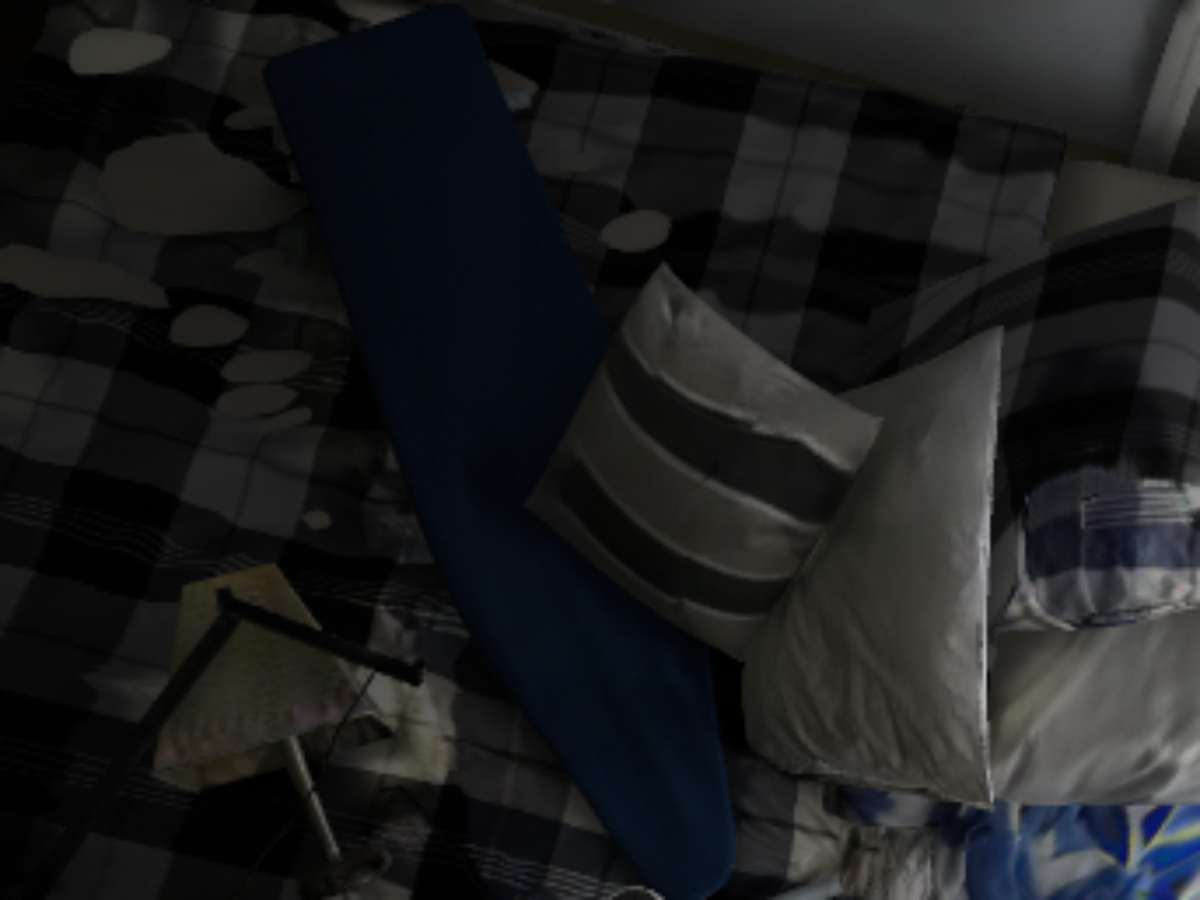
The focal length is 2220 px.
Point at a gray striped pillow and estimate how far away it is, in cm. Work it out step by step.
Location: (701, 418)
Opposite edges: (621, 584), (772, 353)
Span in the image = sqrt((772 - 621)^2 + (584 - 353)^2) = 276 px
Physical span: about 37.1 cm
Depth = focal length * physical span / span in the image = 2220 * 37.1 / 276 = 298.4 cm
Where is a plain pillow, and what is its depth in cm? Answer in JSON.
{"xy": [897, 621], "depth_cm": 277.7}
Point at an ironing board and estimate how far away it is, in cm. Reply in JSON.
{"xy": [407, 155], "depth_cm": 314.4}
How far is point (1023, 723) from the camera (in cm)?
292.0
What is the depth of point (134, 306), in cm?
319.6
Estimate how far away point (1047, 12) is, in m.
3.292
